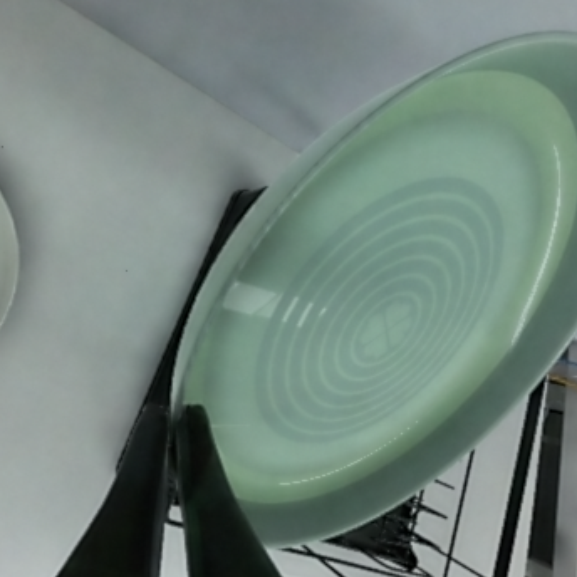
Depth estimate for the pale green plate located at 529,158, please. Answer in a sentence.
Its depth is about 159 millimeters.
quick q: the black dish rack located at 510,530 under 400 millimeters from the cam? Answer yes or no.
no
Say the depth of the surface at 245,497. Tell me briefly.
Estimated at 154 millimeters.
Camera distance of the surface at 455,433? Answer in a sentence.
It's 219 millimeters away.
Depth of the surface at 160,299 from the viewer? Answer in a sentence.
The surface at 160,299 sits about 331 millimeters away.
Given the surface at 520,106 and the surface at 395,440, return the one closer to the camera. Answer in a sentence.
The surface at 520,106 is closer.
